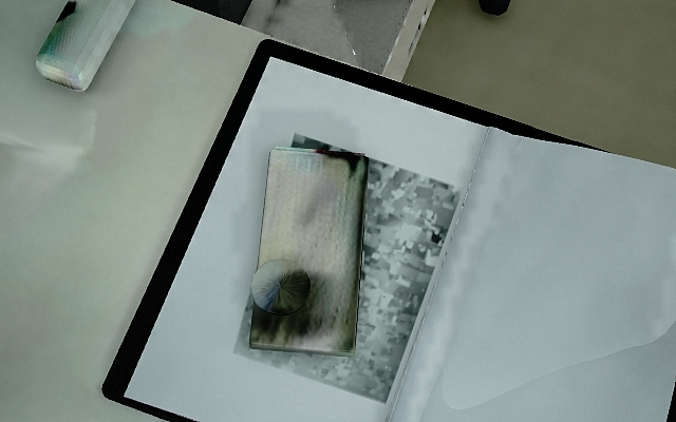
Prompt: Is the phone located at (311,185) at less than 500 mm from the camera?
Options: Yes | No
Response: No

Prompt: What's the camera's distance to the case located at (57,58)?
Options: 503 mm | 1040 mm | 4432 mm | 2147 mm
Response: 1040 mm

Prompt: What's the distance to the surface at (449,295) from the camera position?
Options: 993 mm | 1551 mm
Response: 993 mm

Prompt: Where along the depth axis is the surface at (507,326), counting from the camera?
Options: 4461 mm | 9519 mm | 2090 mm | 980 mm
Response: 980 mm

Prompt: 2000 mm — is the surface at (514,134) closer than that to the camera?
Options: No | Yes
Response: Yes

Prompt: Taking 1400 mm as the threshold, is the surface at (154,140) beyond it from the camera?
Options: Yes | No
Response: No

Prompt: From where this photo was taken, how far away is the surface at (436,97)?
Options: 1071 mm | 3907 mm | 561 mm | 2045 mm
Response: 1071 mm

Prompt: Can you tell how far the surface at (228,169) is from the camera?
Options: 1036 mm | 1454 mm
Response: 1036 mm

